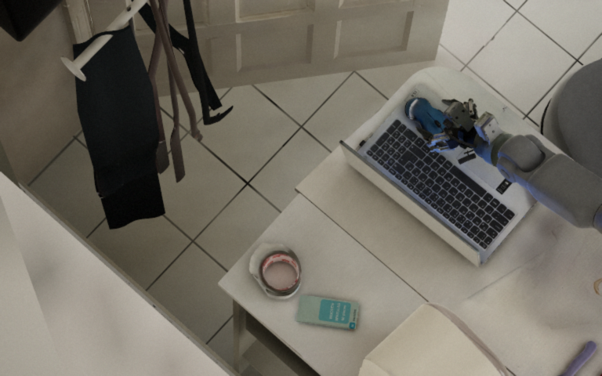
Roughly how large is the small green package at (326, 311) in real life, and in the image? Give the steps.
Physical size ≈ 12.6 cm
Edge pixels: (298, 308), (357, 316)
Apparent size = √((357 − 298)² + (316 − 308)²) = 60 px
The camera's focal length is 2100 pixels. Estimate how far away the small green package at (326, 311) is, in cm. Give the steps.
Depth = focal length × physical size ÷ apparent size = 2100 × 12.6 ÷ 60 = 441.0 cm
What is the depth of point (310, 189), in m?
4.49
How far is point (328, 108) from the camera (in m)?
5.35
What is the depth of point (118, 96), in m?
4.05
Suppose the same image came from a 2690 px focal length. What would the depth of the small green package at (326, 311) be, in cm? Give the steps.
Depth = focal length × physical size ÷ apparent size = 2690 × 12.6 ÷ 60 = 564.9 cm
